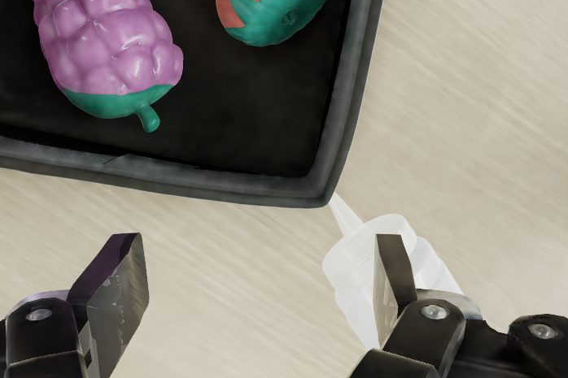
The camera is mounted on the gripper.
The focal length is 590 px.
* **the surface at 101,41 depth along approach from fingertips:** 6.8 cm
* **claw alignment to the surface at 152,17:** 4.5 cm to the left, then 5.8 cm up
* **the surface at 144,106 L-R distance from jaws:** 5.0 cm to the left
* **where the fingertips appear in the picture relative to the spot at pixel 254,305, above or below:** above
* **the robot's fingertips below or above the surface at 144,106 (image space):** below
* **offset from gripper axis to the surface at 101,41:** 6.0 cm to the left, then 5.1 cm up
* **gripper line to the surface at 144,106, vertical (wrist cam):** 2.5 cm up
